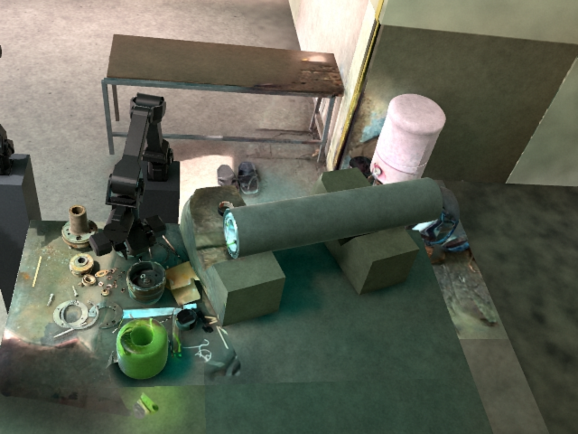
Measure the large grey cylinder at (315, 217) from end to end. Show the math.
Physical span ≈ 63.1 cm
Edges: (224, 234), (441, 194)
Span in pixels = sqrt((441 - 224)^2 + (234 - 194)^2) = 221 px
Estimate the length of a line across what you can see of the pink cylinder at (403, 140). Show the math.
Physical span ≈ 26.2 cm
Edges: (380, 133), (432, 149)
Span in pixels = sqrt((432 - 380)^2 + (149 - 133)^2) = 54 px
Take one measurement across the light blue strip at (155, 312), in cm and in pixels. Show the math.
Physical span ≈ 12.2 cm
Edges: (123, 314), (173, 311)
Span in pixels = sqrt((173 - 123)^2 + (314 - 311)^2) = 50 px
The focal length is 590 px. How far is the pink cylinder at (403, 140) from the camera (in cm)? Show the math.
Distance = focal length * physical span / span in pixels = 590 * 26.2 / 54 = 286.3 cm
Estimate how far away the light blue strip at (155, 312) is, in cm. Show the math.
Distance = focal length * physical span / span in pixels = 590 * 12.2 / 50 = 144.0 cm
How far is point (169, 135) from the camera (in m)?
3.196
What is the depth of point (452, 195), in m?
2.945
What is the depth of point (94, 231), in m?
1.611
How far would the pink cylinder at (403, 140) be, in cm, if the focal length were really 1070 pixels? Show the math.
Distance = focal length * physical span / span in pixels = 1070 * 26.2 / 54 = 519.1 cm
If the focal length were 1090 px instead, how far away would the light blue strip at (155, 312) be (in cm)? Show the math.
Distance = focal length * physical span / span in pixels = 1090 * 12.2 / 50 = 266.0 cm
